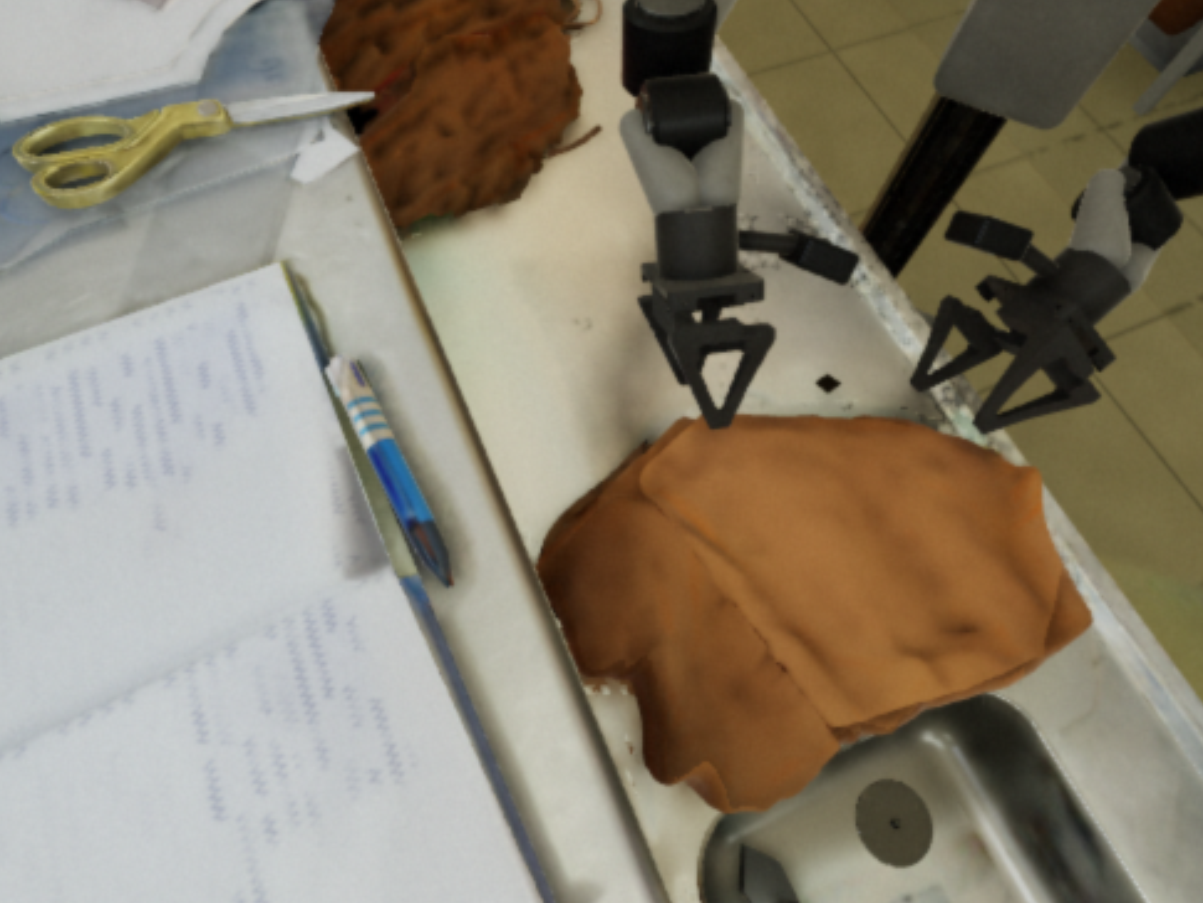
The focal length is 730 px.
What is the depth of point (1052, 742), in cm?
57.2
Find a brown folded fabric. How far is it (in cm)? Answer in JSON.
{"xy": [921, 586], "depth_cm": 50.2}
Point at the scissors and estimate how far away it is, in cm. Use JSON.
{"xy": [162, 130], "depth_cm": 47.3}
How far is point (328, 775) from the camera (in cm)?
32.8
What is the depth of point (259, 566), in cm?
36.5
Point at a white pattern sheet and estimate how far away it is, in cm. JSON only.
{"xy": [48, 3], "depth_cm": 53.2}
